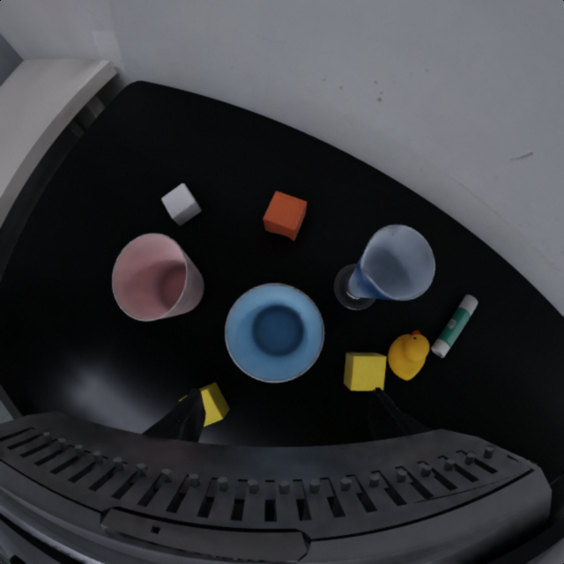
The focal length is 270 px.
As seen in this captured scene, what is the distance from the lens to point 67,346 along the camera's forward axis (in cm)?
28.5

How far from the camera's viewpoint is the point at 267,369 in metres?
0.225

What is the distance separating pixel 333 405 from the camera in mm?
273

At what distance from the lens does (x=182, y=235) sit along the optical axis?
304 mm

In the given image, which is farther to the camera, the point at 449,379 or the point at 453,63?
the point at 449,379

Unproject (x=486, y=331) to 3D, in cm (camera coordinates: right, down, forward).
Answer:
(26.1, 6.4, 28.0)

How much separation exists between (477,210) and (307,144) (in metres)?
0.228

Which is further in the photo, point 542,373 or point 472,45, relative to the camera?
point 542,373

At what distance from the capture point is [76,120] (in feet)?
2.436

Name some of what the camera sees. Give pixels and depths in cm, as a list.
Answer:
- pink cup [159, 282]: 28.8 cm
- yellow block [370, 372]: 24.4 cm
- white block [181, 202]: 28.1 cm
- light blue cup [272, 343]: 28.1 cm
- yellow rubber duck [404, 352]: 25.2 cm
- orange block [286, 210]: 26.9 cm

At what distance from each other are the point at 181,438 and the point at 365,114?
1.039ft

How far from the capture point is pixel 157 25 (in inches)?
8.55

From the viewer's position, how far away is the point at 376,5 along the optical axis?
0.120 metres

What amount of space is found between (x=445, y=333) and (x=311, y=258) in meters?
0.176

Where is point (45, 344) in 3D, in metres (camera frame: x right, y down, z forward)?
(-0.342, 0.090, 0.286)

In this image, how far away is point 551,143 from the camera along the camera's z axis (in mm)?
125

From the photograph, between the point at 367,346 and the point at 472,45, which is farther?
the point at 367,346

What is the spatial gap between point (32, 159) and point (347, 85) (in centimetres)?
51.8
